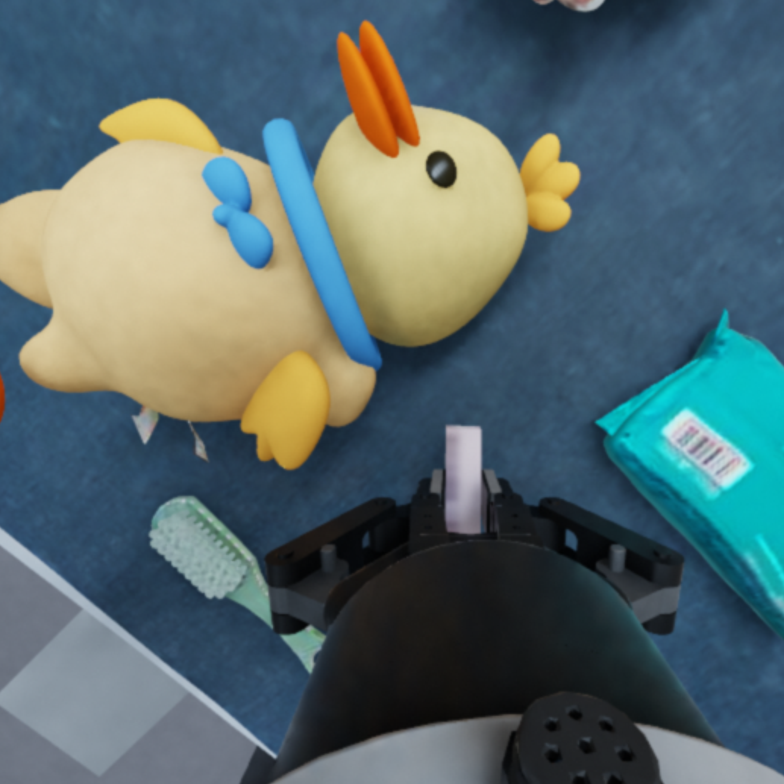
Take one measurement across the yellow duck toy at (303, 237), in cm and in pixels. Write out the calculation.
Actual size ≈ 19.0 cm
Opposite edges: (36, 382), (492, 135)
Size in pixels = √((492 − 36)² + (382 − 135)²) = 519 px
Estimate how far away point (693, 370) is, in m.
0.228
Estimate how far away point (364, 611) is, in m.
0.074
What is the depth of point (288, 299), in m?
0.147
